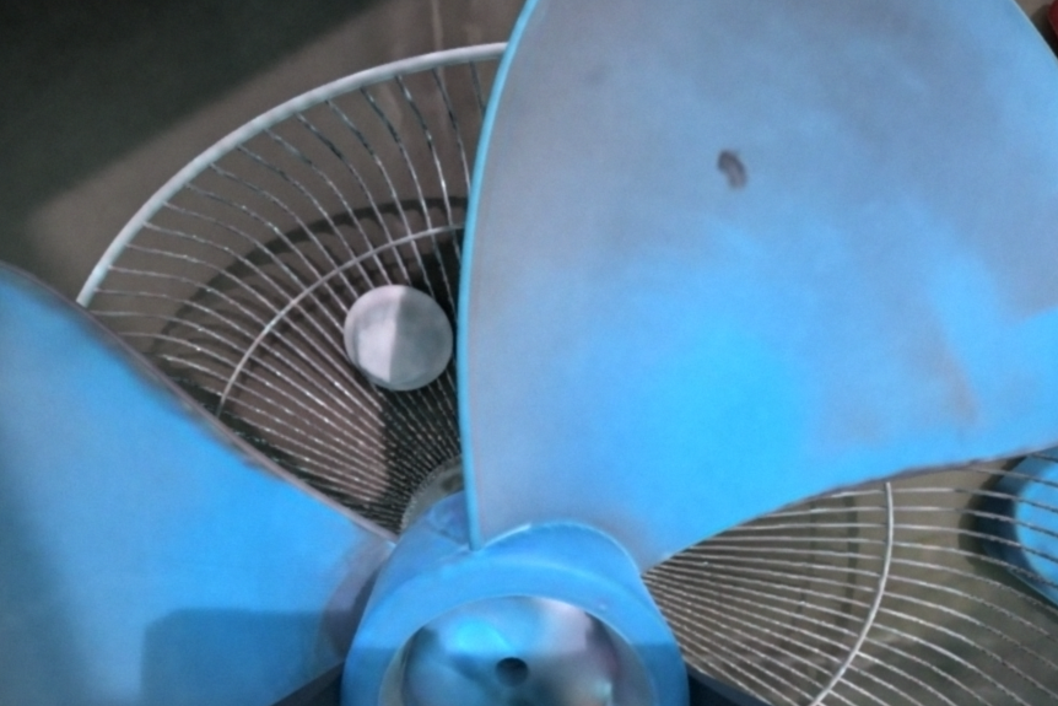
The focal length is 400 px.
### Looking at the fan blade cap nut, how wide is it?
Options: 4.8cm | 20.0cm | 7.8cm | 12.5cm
4.8cm

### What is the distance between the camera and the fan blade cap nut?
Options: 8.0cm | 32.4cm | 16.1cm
16.1cm

